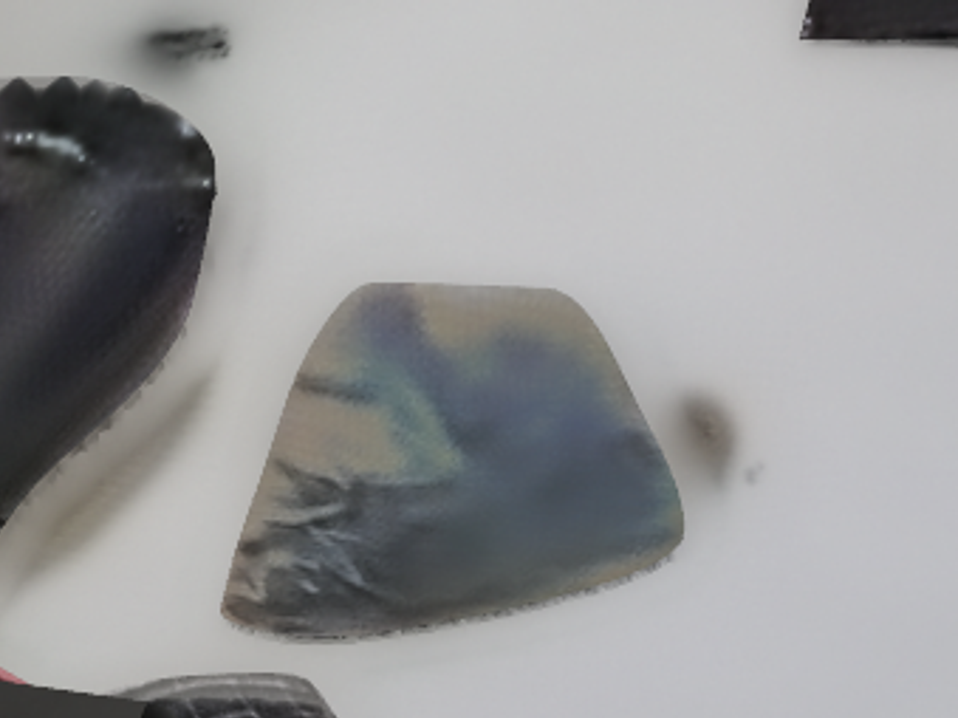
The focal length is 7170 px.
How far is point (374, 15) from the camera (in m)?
2.16
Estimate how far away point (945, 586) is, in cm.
193.1
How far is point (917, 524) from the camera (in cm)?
195.2
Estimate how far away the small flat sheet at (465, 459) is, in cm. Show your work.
Real size ≈ 11.1 cm
Edge pixels: (265, 459), (666, 459)
Size in the image = 666 - 265 = 401 px
Depth = focal length * real size / size in the image = 7170 * 11.1 / 401 = 198.5 cm
